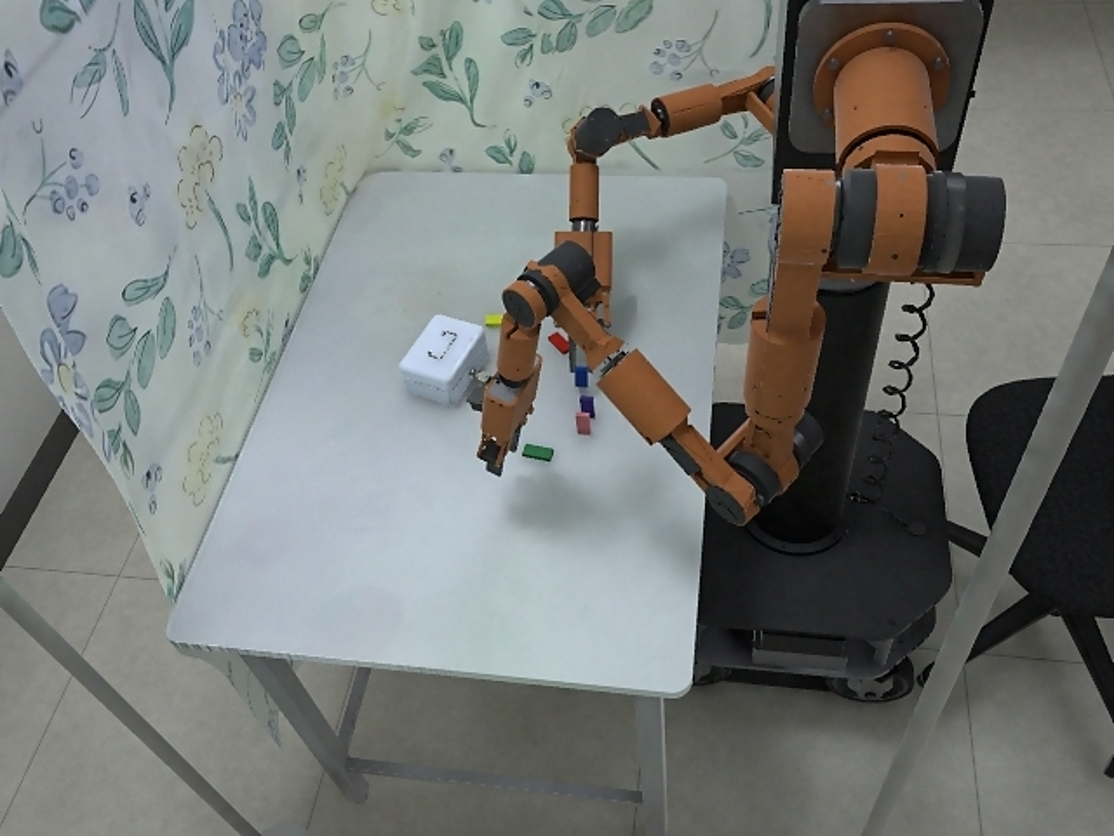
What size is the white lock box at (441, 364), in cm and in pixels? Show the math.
Real span ~ 13.3 cm
Edges: (419, 395), (471, 324)
Span in the image = sqrt((471 - 419)**2 + (395 - 324)**2) = 88 px
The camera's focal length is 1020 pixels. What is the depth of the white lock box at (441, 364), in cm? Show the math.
Distance from the camera = focal length * real span / span in the image = 1020 * 13.3 / 88 = 154.2 cm
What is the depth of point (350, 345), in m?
1.633
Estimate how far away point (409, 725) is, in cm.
200.1
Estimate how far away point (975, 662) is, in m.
1.973
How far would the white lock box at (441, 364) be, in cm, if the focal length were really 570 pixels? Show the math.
Distance from the camera = focal length * real span / span in the image = 570 * 13.3 / 88 = 86.1 cm
